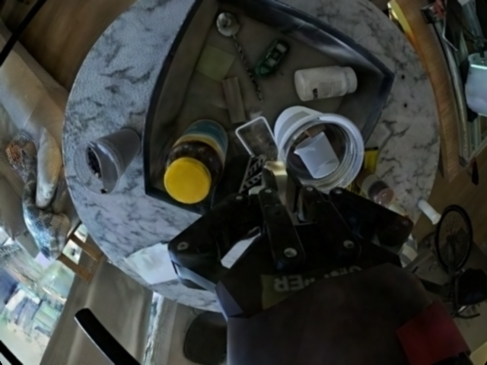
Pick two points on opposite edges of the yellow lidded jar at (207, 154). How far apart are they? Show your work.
Actual size: about 6.9 cm
Edge pixels: (177, 140), (224, 162)
Apparent size = sqrt((224 - 177)^2 + (162 - 140)^2) = 52 px
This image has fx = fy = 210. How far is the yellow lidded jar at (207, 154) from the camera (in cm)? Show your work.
Depth = focal length * actual size / apparent size = 210 * 6.9 / 52 = 27.9 cm
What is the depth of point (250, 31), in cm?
27.5
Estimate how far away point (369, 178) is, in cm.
37.3
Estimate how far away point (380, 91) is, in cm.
23.4
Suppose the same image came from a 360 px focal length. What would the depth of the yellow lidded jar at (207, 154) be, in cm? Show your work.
Depth = focal length * actual size / apparent size = 360 * 6.9 / 52 = 47.8 cm
